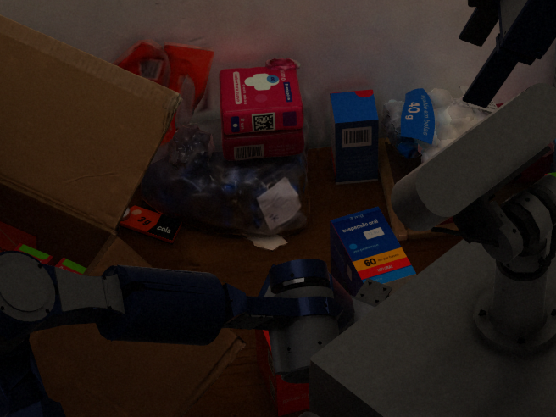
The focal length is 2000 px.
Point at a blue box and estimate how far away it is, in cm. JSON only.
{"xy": [358, 113], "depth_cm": 230.6}
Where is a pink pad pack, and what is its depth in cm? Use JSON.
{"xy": [259, 101], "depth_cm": 223.8}
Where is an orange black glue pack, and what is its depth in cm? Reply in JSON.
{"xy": [162, 230], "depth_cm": 229.5}
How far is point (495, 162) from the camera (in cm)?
145.1
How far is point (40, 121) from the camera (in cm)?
196.9
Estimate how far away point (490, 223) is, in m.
1.438
